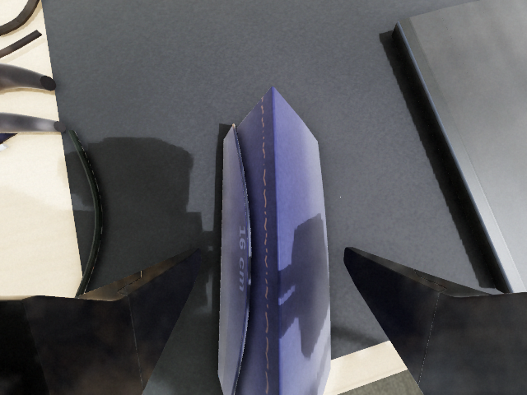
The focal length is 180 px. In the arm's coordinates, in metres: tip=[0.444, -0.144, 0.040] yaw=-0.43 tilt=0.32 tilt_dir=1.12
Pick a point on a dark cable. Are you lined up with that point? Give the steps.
Dark cable: at (16, 24)
Spot straight below the gripper: (270, 250)
Offset right in the picture ~ -0.207 m
Offset up in the picture ~ 0.181 m
Picture right, in the arm's axes = (cos(yaw), sin(yaw)) = (cos(-0.43), sin(-0.43)) = (0.909, -0.417)
Picture up, in the arm's axes = (-sin(yaw), cos(yaw)) = (0.417, 0.909)
Move = offset right * picture right + offset up * picture up = -0.207 * (0.909, -0.417) + 0.181 * (0.417, 0.909) = (-0.113, 0.251) m
Goal = tip + move = (0.444, -0.144) + (-0.113, 0.251) = (0.331, 0.107) m
Length of the move = sqrt((-0.113)**2 + 0.251**2) = 0.275 m
Lined up (within 0.02 m)? 0.275 >= 0.02, so no
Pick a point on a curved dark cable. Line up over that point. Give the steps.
Curved dark cable: at (95, 185)
Spot straight below the gripper: (270, 250)
Offset right in the picture ~ -0.127 m
Offset up in the picture ~ 0.046 m
Picture right, in the arm's axes = (cos(yaw), sin(yaw)) = (cos(-0.43), sin(-0.43)) = (0.909, -0.417)
Picture up, in the arm's axes = (-sin(yaw), cos(yaw)) = (0.417, 0.909)
Move = offset right * picture right + offset up * picture up = -0.127 * (0.909, -0.417) + 0.046 * (0.417, 0.909) = (-0.096, 0.095) m
Goal = tip + move = (0.444, -0.144) + (-0.096, 0.095) = (0.348, -0.049) m
Length of the move = sqrt((-0.096)**2 + 0.095**2) = 0.135 m
Lined up to begin with (within 0.02 m)? 0.135 >= 0.02, so no
